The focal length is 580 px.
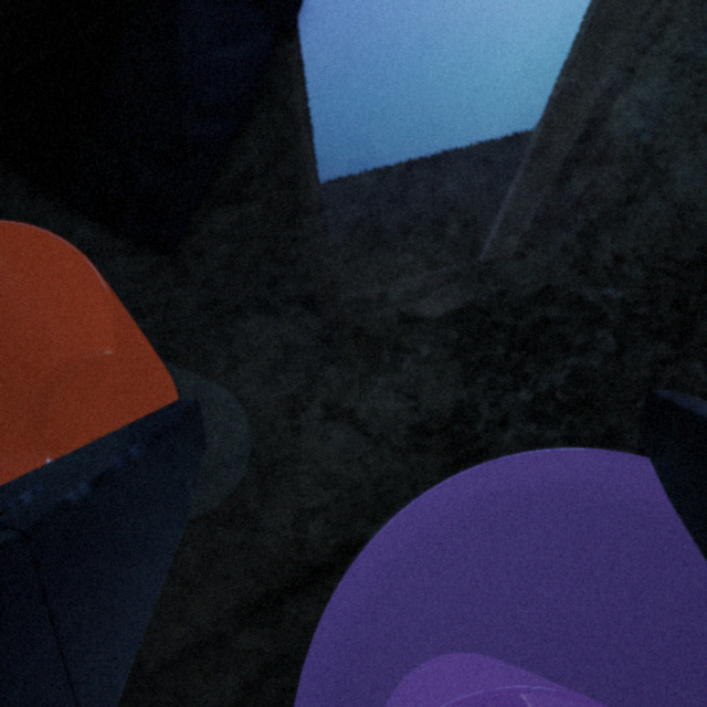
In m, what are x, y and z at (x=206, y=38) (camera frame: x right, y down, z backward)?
(-0.069, -0.147, -0.271)

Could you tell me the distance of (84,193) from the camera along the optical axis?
248 millimetres

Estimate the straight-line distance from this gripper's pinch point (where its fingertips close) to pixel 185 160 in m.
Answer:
0.190

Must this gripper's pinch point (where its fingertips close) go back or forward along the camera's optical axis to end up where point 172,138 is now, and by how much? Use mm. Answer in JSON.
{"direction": "forward", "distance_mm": 141}

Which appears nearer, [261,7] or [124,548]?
[124,548]

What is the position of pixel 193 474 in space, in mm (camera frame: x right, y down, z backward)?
(-29, 22, -106)

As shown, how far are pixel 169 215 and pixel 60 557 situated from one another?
201mm

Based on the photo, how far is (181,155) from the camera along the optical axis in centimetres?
25.2

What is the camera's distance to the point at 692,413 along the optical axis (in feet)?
0.312

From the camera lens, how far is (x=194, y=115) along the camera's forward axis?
0.257 metres

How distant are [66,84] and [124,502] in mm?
250

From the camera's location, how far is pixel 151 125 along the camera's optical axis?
25.7 centimetres

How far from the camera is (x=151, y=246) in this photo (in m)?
0.241

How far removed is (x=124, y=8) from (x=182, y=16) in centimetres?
2.8

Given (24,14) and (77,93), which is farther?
(77,93)

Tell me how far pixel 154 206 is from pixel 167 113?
0.046 metres

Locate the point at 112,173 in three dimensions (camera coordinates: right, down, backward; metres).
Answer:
(-0.104, -0.078, -0.251)

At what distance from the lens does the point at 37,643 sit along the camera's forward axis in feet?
0.209

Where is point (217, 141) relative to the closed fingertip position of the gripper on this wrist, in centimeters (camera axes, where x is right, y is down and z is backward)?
(-7.3, -10.6, -14.0)

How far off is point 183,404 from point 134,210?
0.552 feet

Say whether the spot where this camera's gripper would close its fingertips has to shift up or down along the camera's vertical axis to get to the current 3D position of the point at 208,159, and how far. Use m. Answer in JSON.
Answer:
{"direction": "up", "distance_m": 0.097}

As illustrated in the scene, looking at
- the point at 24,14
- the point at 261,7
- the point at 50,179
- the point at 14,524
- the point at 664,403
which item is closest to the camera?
the point at 14,524

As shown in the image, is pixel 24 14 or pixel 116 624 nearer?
pixel 116 624

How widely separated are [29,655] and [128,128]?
0.800 feet

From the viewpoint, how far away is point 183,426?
10.0cm

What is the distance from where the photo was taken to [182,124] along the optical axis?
0.840ft

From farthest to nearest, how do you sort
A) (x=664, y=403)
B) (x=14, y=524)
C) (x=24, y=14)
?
(x=24, y=14) → (x=664, y=403) → (x=14, y=524)
